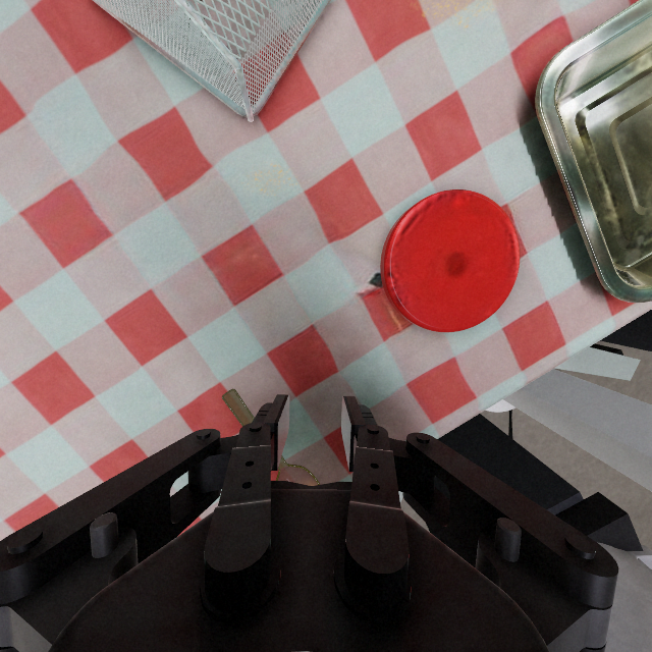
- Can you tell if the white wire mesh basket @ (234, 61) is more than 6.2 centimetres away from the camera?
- Yes.
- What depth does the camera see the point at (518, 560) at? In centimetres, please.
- Around 6.3 centimetres.
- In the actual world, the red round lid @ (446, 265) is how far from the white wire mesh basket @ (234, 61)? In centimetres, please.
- Around 16.4 centimetres.
